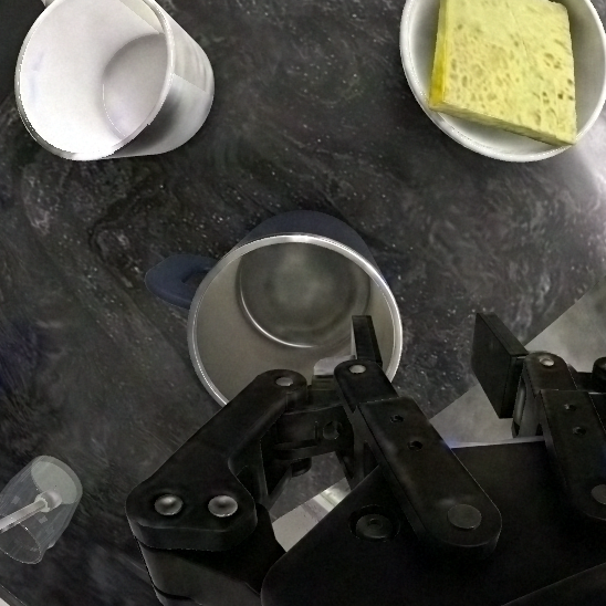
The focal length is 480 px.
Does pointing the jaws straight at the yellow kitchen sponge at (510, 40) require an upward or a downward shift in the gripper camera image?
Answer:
Up.
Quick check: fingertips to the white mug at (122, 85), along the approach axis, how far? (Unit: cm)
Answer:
12.7 cm.
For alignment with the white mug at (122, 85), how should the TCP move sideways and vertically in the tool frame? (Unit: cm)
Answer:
Left 15.5 cm / up 10.5 cm.
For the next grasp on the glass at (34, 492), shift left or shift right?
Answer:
Left.
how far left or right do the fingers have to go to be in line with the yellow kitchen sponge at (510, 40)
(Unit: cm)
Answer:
Right 5.9 cm.
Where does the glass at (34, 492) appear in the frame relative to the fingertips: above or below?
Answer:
Below.
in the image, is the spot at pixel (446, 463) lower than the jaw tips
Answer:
Yes.
